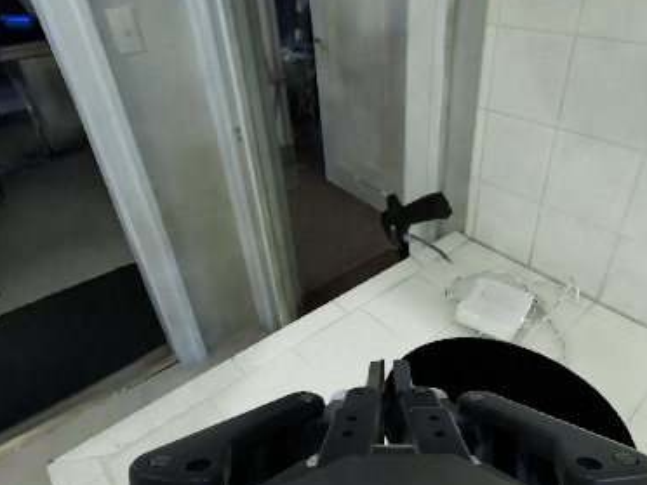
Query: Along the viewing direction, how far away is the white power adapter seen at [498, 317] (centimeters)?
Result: ~54.2 centimeters.
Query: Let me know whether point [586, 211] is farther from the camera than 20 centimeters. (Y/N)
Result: Y.
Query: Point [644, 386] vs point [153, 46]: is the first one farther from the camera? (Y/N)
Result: N.
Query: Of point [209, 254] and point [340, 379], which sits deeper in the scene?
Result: Point [209, 254].
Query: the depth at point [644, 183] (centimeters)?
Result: ~47.5 centimeters.
